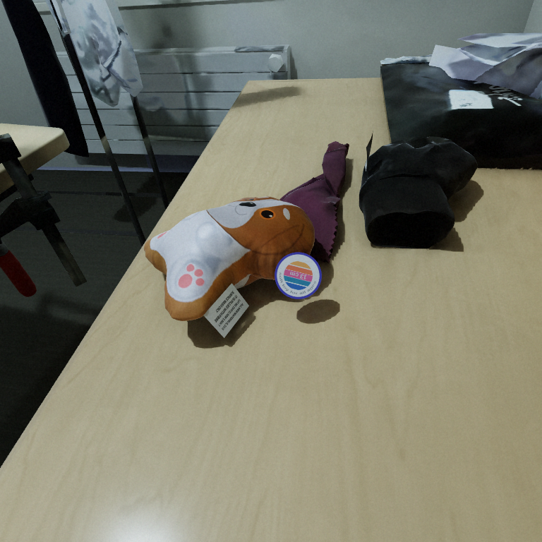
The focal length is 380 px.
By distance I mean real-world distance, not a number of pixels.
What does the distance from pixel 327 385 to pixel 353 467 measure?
50 millimetres

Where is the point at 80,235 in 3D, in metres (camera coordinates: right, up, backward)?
(-0.852, 0.159, -1.704)

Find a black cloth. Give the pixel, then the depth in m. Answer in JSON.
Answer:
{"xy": [396, 175], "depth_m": 0.336}

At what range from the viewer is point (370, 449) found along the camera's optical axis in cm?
21.2

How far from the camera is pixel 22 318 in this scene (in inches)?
53.38

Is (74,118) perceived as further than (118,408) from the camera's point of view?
Yes

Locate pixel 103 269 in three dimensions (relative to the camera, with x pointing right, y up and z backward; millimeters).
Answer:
(-667, 4, -1519)

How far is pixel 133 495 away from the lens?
20.4 cm

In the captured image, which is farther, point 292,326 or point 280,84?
point 280,84

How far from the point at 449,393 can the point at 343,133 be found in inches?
15.05

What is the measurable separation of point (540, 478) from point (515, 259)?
0.177 meters

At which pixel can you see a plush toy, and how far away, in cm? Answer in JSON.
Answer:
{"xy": [231, 238], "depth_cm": 26.6}

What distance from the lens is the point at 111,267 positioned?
1524mm

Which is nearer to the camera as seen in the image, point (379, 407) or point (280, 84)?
point (379, 407)

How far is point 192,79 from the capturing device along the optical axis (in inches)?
65.35

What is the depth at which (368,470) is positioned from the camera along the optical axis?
0.671 feet

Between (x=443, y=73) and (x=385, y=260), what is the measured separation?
424mm

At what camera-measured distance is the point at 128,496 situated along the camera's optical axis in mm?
204

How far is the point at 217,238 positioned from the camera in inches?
10.44
